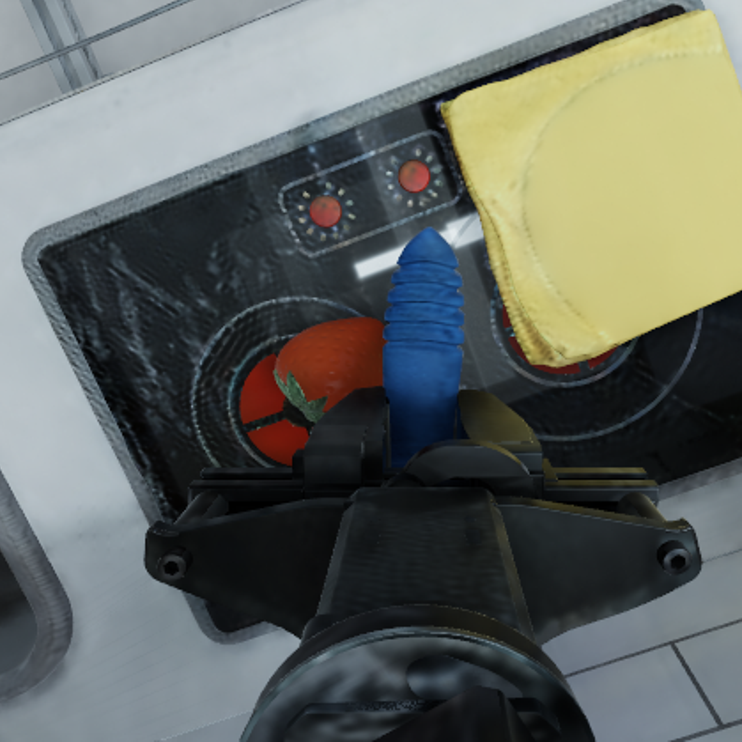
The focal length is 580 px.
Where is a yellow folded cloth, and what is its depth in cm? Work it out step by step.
Position in the image: (585, 179)
Edge pixels: (571, 56), (669, 322)
Size in pixels = √((669 - 571)² + (322 - 56)²) = 283 px
Real size ≈ 10.6 cm
Distance from the camera = focal length · real size / size in pixels = 580 · 10.6 / 283 = 21.7 cm
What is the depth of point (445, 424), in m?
0.162
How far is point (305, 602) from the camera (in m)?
0.107
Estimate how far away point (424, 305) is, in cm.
15.8
